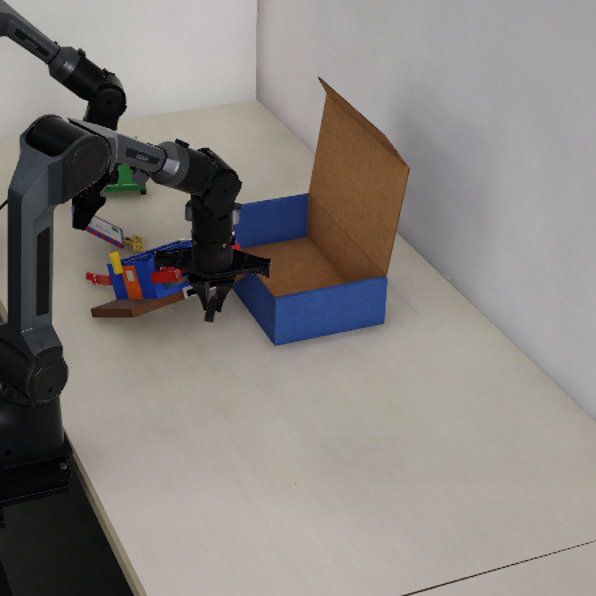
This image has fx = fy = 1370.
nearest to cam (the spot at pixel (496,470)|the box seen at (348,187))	the spot at pixel (496,470)
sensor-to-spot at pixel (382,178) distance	2.08 m
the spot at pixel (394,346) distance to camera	2.08 m
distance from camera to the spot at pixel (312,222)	2.32 m
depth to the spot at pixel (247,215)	2.29 m
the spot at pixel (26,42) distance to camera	2.09 m
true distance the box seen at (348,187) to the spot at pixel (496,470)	0.57 m
